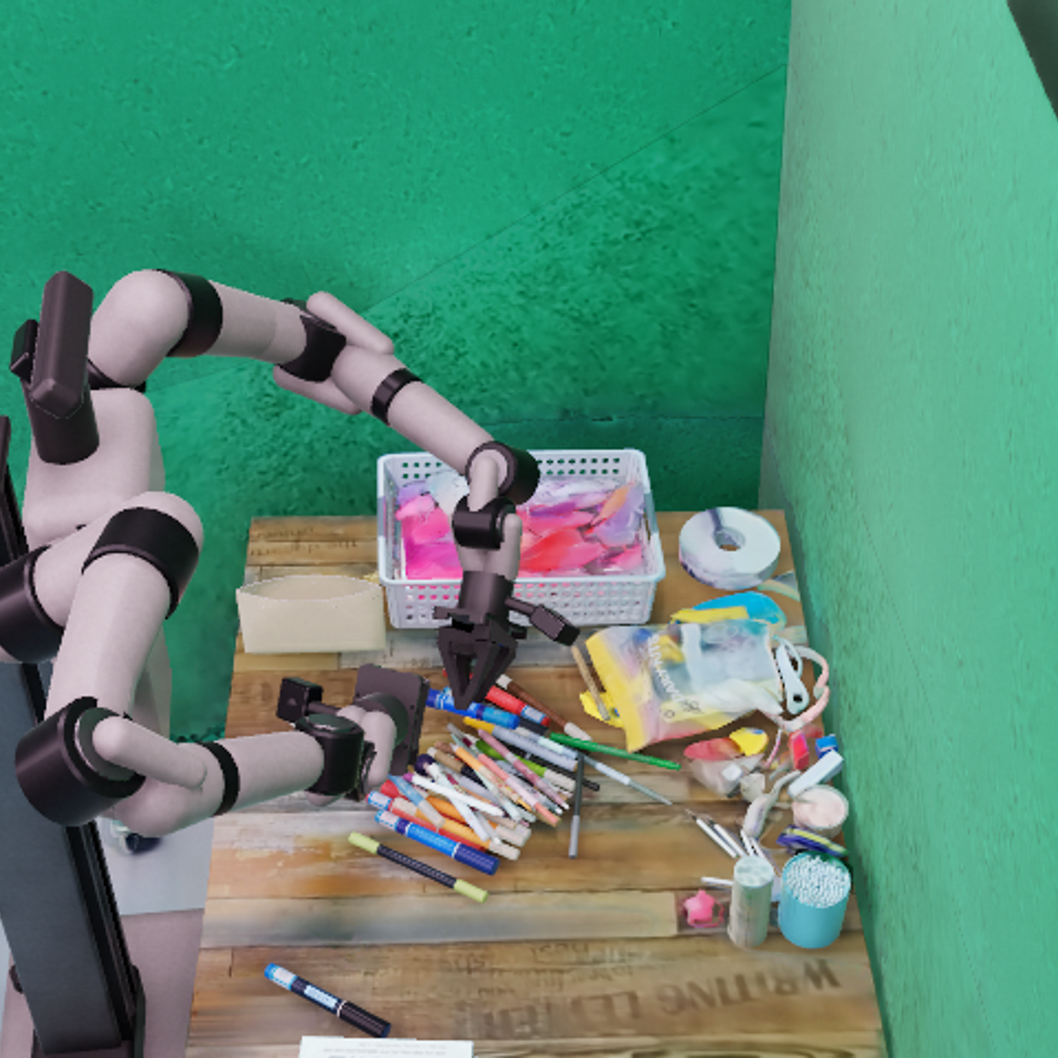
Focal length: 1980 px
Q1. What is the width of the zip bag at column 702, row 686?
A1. 0.19 meters

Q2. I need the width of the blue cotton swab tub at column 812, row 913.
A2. 0.07 meters

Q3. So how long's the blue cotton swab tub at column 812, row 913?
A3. 0.10 meters

